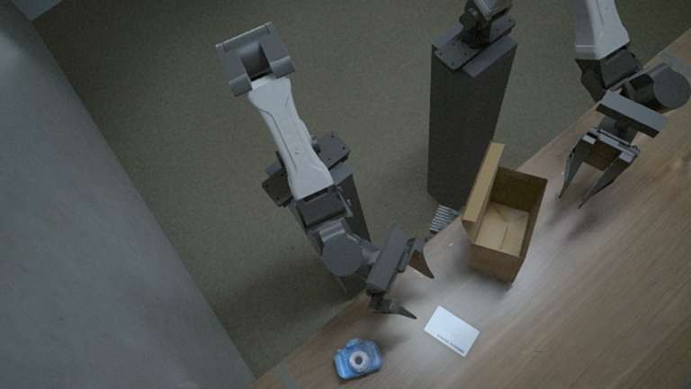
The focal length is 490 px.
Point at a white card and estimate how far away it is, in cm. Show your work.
Pixel: (450, 325)
Edges: (431, 317), (472, 344)
Size in the image = √((472 − 431)² + (344 − 317)²) = 49 px
True size ≈ 8.6 cm
Distance from the camera = focal length × true size ÷ size in the image = 490 × 8.6 ÷ 49 = 86.0 cm
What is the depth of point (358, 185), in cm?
201.9
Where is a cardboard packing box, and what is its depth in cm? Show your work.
Pixel: (505, 245)
Edges: (481, 272), (515, 171)
Size in the image = √((515 − 481)² + (272 − 171)²) = 107 px
True size ≈ 19.9 cm
Distance from the camera = focal length × true size ÷ size in the image = 490 × 19.9 ÷ 107 = 91.1 cm
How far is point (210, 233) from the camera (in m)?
2.022
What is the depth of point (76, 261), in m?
1.057
